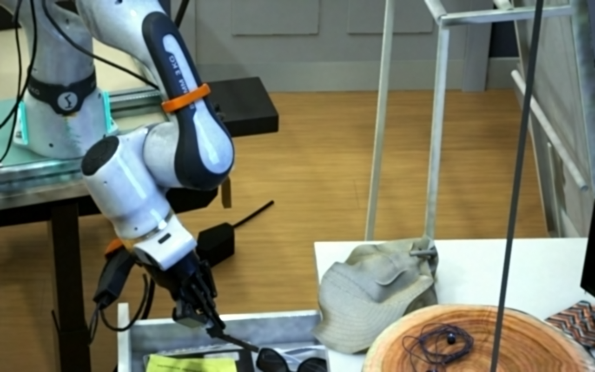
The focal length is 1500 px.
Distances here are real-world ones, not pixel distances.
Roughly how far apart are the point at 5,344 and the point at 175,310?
1.29 metres

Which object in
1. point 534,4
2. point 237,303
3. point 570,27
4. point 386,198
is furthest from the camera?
point 386,198

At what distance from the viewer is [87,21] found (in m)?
2.13

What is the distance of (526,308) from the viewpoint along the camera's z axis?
93.14 inches

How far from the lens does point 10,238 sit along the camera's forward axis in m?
3.75

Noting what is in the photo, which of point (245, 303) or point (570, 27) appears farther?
point (245, 303)

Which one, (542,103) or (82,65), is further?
(542,103)

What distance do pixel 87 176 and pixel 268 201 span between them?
181.0cm

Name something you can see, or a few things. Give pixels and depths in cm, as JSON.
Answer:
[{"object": "earphones", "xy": [452, 335], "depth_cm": 217.5}, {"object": "flat dark strip", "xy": [254, 348], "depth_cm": 230.2}]

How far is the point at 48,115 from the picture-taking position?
2.60 m

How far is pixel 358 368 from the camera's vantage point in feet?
7.33

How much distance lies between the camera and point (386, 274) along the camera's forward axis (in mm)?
2350

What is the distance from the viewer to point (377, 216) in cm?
387.5

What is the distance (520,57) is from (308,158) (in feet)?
3.25

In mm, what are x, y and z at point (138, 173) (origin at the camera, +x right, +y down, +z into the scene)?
(-226, -18, 2134)

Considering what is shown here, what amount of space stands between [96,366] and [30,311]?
26.0cm

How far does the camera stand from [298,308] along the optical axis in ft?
11.63

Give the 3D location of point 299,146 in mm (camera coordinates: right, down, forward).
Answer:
(6, -110, 4153)
